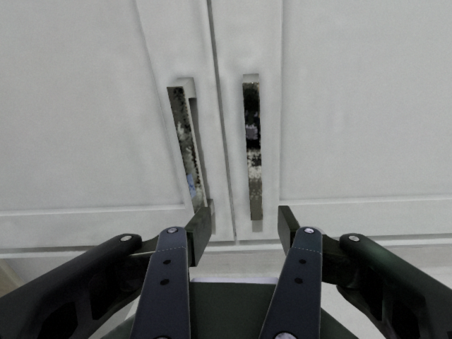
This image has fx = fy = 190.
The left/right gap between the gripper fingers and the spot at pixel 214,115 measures 3.3 centimeters to the left.
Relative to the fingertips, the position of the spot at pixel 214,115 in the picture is higher.
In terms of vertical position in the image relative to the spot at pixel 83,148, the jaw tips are further down.
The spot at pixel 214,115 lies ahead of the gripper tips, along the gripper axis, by 6.0 centimeters.
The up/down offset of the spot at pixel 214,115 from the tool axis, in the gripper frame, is 8.2 centimeters up.
